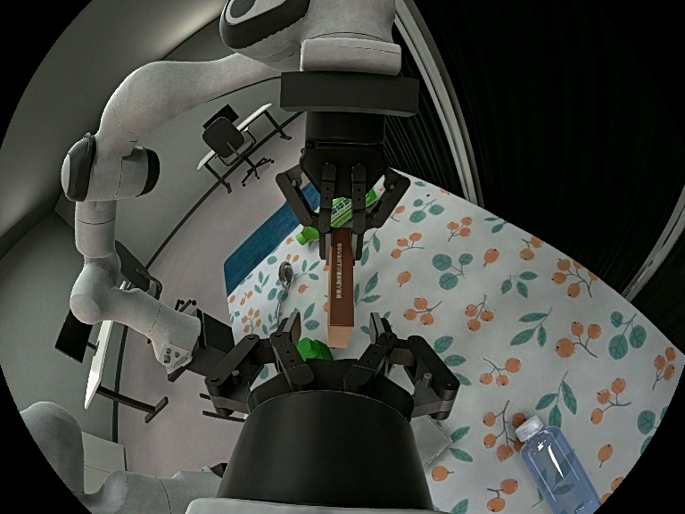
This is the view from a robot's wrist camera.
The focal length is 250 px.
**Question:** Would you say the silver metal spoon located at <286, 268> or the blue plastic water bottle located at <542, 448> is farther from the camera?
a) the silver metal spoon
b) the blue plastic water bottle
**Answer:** a

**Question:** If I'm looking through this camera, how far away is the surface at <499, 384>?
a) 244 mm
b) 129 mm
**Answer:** a

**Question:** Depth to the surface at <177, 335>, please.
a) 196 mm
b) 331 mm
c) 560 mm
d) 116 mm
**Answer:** c

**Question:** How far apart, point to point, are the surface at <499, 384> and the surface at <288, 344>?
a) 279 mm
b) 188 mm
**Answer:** a

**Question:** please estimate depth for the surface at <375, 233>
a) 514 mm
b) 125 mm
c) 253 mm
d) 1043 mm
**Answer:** a

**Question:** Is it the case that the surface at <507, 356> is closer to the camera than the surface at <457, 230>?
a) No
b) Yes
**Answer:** b

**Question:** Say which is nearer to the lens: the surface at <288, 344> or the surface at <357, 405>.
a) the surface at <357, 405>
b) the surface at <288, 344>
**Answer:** a

